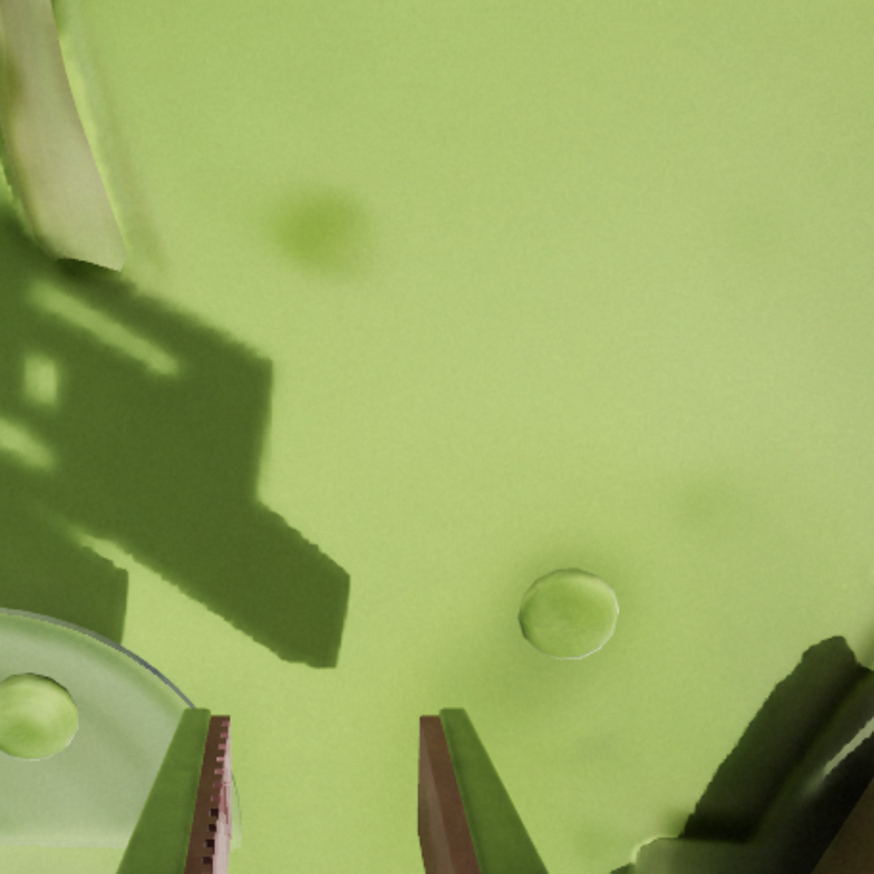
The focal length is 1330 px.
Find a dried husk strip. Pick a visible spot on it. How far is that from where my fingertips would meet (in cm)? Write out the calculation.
Where the fingertips would meet: pixel (324, 775), depth ≈ 20.3 cm
Dried husk strip: pixel (45, 115), depth ≈ 18.8 cm
Ahead = object depth - fingertip depth = 18.8 - 20.3 = -1.5 cm
Right of the fingertips ≈ -4.0 cm
Down from the fingertips ≈ -9.7 cm
Straight-line distance = √(ahead² + right² + down²) = √((-1.5)² + (-4.0)² + (-9.7)²) = 10.6 cm
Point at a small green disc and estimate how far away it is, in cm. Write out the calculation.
Pixel: (566, 625)
Edges: (534, 647), (601, 581)
Apparent size = √((601 - 534)² + (647 - 581)²) = 94 px
True size ≈ 1.6 cm
Depth = focal length × true size / apparent size = 1330 × 1.6 / 94 = 22.6 cm
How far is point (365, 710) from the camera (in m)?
0.236
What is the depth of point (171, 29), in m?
0.190
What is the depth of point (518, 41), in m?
0.190
